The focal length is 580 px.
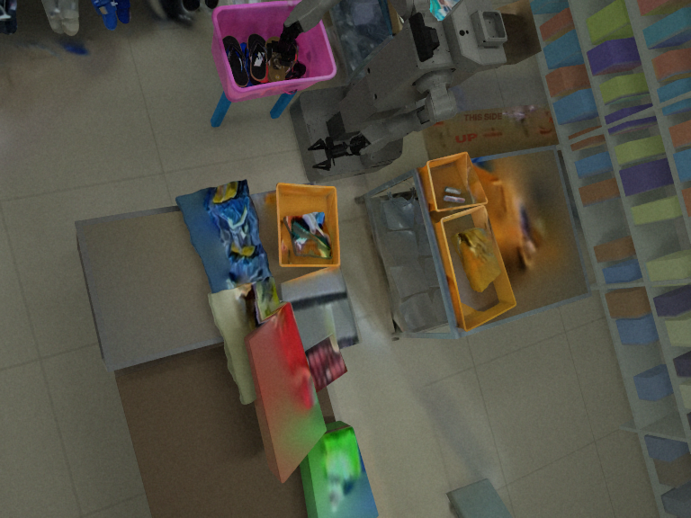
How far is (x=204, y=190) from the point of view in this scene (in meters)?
2.44

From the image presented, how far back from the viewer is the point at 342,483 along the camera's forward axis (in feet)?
8.36

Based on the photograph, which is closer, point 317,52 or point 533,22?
point 317,52

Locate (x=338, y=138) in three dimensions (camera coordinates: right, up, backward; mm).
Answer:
(-38, 677, -3258)

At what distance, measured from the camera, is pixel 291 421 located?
7.723ft

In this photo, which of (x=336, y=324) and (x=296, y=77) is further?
(x=296, y=77)

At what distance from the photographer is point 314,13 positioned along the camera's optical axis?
102.88 inches

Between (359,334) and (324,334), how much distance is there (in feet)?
0.55

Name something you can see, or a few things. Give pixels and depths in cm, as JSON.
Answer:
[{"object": "yellow bag", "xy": [479, 242], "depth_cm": 291.8}, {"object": "black flip flop", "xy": [258, 41], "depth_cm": 289.1}, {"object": "pale packs", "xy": [233, 323], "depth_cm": 240.1}, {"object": "blue packs", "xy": [233, 248], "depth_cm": 246.4}]

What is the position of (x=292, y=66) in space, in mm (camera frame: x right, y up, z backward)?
(-267, 976, -2958)

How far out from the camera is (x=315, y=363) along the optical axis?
8.298ft

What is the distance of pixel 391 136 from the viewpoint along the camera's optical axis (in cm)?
269.1

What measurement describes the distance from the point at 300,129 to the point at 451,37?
1.26m

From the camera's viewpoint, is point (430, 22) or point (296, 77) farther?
point (296, 77)

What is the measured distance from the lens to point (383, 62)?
8.120 ft

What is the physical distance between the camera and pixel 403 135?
8.974 ft

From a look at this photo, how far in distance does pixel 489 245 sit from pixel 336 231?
833 mm

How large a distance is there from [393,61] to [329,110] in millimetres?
970
